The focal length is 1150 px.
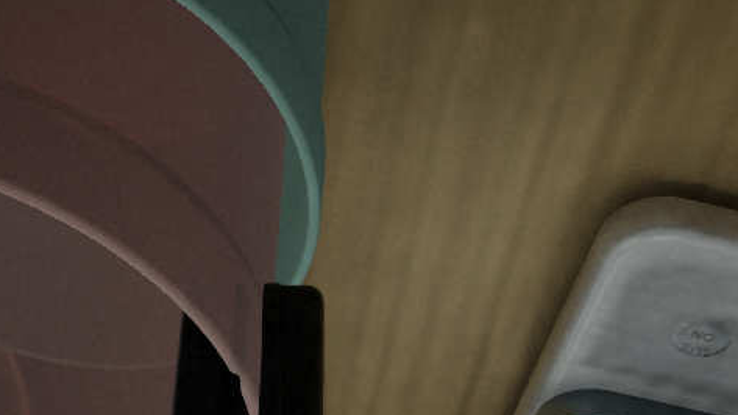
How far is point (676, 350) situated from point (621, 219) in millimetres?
35

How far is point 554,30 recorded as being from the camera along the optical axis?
225 millimetres

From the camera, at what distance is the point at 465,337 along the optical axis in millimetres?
284

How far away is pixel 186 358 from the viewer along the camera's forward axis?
12.0cm

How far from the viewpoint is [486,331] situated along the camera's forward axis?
0.281 metres

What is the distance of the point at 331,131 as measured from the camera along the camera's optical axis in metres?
0.247

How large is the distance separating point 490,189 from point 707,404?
0.071 metres

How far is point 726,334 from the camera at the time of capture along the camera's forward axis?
24.8 cm

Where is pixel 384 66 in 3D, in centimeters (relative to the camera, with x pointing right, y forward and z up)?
(0.3, 23.5, 2.8)

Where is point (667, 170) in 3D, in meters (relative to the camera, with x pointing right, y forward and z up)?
(0.062, 0.243, 0.007)

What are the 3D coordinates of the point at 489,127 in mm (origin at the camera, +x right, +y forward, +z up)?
(25, 241, 17)

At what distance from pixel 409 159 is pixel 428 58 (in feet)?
0.086

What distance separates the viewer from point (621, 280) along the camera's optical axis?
24.2 cm

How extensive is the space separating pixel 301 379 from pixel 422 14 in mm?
123

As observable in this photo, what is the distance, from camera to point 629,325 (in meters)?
0.250

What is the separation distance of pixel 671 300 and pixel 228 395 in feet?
0.493

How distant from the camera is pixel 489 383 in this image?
0.293 m
